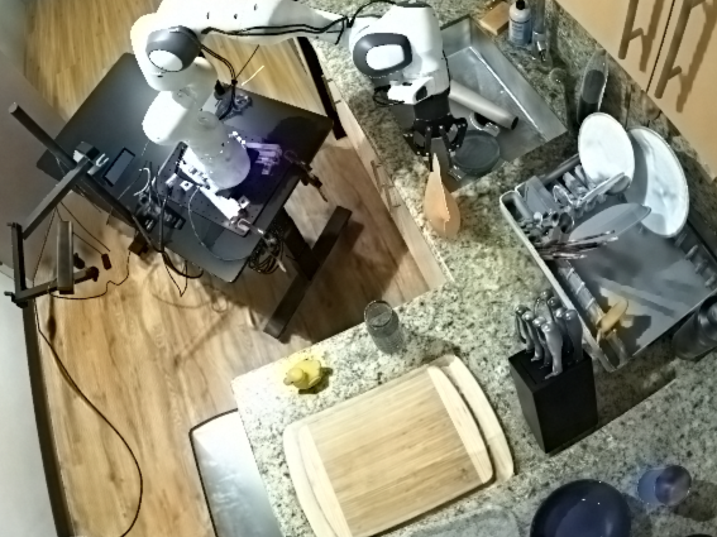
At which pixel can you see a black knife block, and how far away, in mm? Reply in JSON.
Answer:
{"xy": [569, 416], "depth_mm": 1058}

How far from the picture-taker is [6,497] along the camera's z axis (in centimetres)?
175.0

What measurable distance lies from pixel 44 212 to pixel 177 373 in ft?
3.573

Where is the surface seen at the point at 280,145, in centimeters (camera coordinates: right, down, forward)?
(-23.7, -37.2, 167.5)

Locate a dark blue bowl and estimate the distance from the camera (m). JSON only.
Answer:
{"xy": [574, 511], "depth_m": 0.979}

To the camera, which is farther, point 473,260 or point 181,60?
point 473,260

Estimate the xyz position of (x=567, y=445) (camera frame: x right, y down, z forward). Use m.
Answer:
(0.449, 0.393, 1.136)

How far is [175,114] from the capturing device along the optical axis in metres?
1.247

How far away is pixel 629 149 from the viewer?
111.9 centimetres

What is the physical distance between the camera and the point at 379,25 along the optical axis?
964 mm

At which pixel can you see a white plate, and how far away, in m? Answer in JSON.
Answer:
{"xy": [606, 139], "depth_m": 1.197}

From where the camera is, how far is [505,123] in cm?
159.0

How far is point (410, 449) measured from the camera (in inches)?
45.82

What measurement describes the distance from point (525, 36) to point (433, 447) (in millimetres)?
1128

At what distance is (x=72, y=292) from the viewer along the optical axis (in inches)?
41.94

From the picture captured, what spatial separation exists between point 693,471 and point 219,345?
1800 millimetres

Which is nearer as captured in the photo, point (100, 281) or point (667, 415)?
point (667, 415)

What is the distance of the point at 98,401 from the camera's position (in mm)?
2255

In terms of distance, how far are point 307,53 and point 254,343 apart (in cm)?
116.0

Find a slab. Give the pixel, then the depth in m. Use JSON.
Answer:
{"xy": [291, 442], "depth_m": 1.225}
